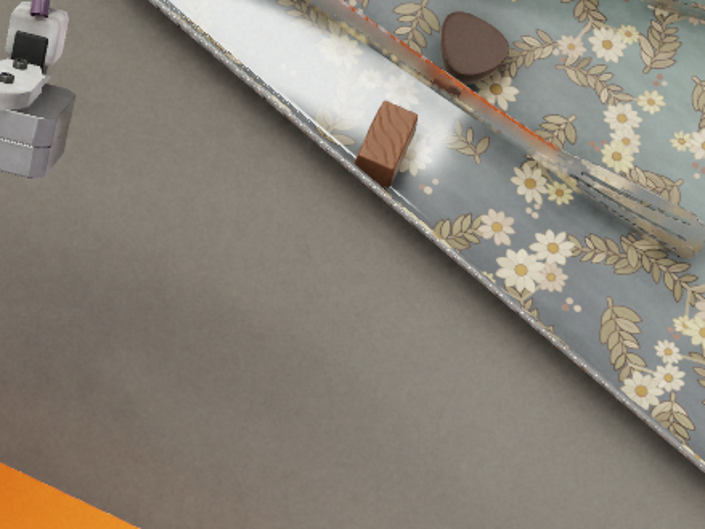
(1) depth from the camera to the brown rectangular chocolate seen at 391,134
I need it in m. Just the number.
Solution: 1.24
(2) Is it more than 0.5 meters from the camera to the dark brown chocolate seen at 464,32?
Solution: Yes
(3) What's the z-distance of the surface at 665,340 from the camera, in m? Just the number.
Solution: 1.24
